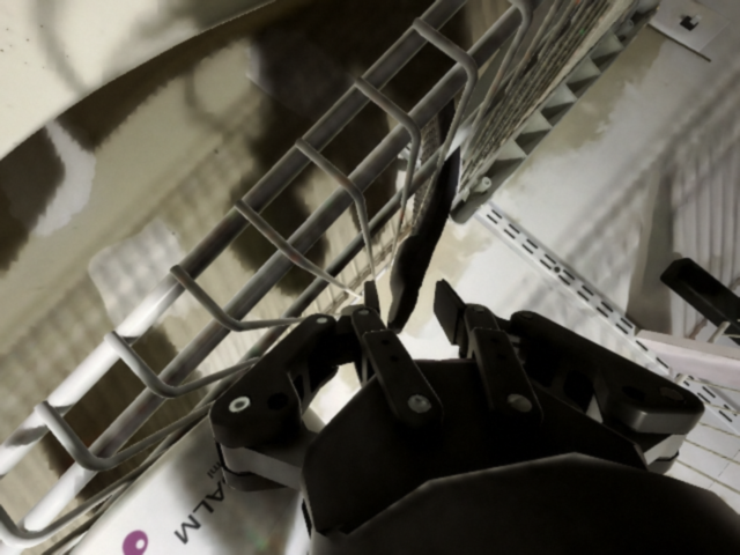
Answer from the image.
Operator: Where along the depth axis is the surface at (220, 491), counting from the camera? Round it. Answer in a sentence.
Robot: The z-distance from the camera to the surface at (220, 491) is 0.10 meters.
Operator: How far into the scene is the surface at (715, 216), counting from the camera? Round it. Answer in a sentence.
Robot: From where the picture was taken, the surface at (715, 216) is about 0.39 meters away.
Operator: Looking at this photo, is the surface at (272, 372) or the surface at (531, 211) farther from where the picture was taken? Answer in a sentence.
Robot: Of the pair the surface at (272, 372) and the surface at (531, 211), the one farther out is the surface at (531, 211).
